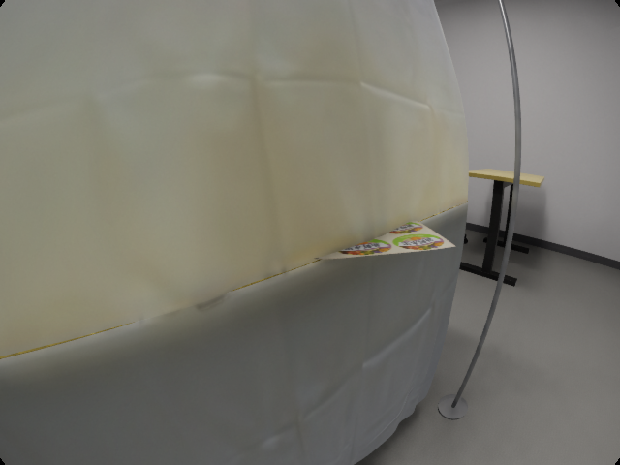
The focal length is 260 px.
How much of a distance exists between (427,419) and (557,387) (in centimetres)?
63.0

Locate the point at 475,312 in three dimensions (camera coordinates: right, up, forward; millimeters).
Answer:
(938, -454, 1251)

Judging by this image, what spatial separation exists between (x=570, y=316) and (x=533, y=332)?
0.397m

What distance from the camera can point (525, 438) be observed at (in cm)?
48.3

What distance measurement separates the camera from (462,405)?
0.708 m

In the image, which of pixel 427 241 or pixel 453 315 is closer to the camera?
pixel 427 241

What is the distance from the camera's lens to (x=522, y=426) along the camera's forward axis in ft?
1.744

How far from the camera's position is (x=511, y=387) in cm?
71.5

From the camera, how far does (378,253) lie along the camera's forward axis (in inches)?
10.86

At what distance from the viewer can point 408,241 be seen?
30.6cm

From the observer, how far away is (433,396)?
2.587 feet

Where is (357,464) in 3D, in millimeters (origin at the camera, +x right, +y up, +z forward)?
(145, -703, 573)

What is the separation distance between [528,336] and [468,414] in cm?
63.7

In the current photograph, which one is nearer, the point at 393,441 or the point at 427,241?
the point at 427,241

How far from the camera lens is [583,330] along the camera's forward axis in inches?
32.87

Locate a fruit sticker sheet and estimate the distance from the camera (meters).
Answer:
(398, 242), 0.304 meters

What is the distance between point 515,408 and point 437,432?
34.6cm

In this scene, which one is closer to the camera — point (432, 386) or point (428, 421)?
point (428, 421)
